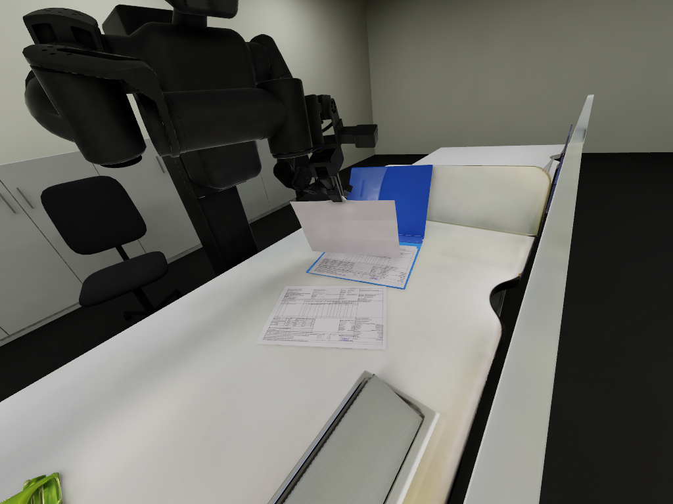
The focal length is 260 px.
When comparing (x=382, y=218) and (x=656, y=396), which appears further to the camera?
(x=656, y=396)

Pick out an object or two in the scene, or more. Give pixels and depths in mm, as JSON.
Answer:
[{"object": "white printed form", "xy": [359, 218], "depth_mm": 709}, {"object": "white desk divider", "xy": [512, 191], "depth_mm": 809}, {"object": "blue ring binder", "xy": [386, 181], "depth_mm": 985}]

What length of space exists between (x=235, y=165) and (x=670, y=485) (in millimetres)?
1676

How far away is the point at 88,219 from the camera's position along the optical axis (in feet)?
5.361

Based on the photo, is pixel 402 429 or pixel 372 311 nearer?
pixel 402 429

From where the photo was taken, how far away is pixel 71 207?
1579mm

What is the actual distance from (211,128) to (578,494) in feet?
4.693

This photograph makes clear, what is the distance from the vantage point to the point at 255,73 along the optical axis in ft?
2.369

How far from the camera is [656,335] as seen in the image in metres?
1.262

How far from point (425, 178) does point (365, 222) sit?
36.8 cm

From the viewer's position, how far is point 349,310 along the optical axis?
0.645 m

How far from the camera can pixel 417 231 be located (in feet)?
3.010

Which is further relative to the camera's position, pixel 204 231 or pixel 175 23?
pixel 204 231

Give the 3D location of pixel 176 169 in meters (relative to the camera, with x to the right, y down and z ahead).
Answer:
(-0.533, -0.275, 0.862)

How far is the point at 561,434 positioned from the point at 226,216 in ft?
4.912

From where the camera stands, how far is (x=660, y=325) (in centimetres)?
130.1

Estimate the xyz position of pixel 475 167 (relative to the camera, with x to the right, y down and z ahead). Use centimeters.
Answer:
(45.2, -27.4, 84.1)

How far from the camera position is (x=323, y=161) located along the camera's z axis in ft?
1.850
